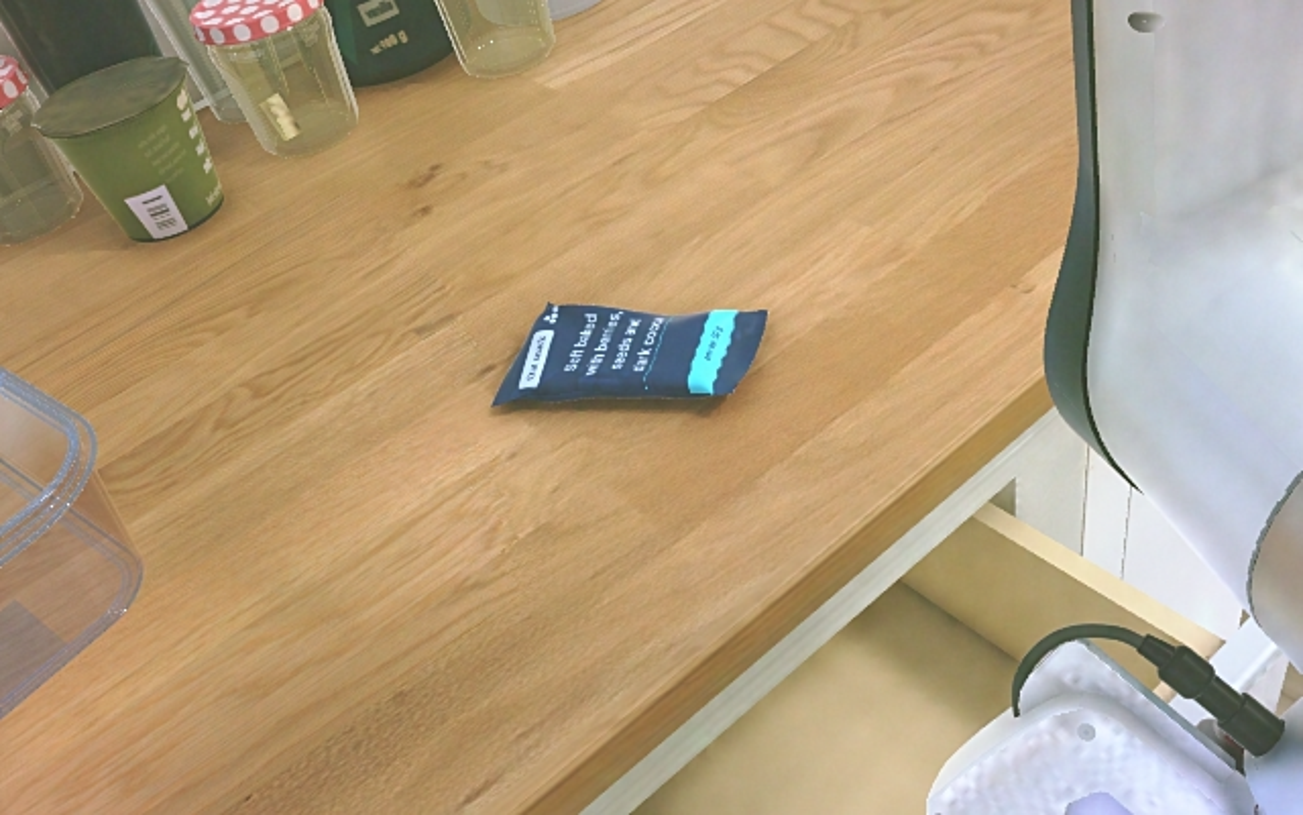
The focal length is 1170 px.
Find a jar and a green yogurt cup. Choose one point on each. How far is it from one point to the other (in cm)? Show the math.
Jar: pixel (298, 111), depth ≈ 74.9 cm
Green yogurt cup: pixel (163, 155), depth ≈ 69.1 cm
Gap across the image ≈ 7.4 cm
Depth gap = 74.9 - 69.1 = 5.8 cm
Straight-line distance = √(gap across the image² + depth gap²) = √(7.4² + 5.8²) = 9.4 cm
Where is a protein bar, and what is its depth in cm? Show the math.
Position in the image: (577, 359)
Edge pixels: (517, 354), (759, 345)
Span in the image = √((759 - 517)² + (354 - 345)²) = 242 px
True span ≈ 11.2 cm
Distance from the camera = focal length × true span / span in the image = 1170 × 11.2 / 242 = 54.1 cm
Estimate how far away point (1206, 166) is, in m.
0.265
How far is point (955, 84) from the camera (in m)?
0.672
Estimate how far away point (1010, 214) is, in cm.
57.0
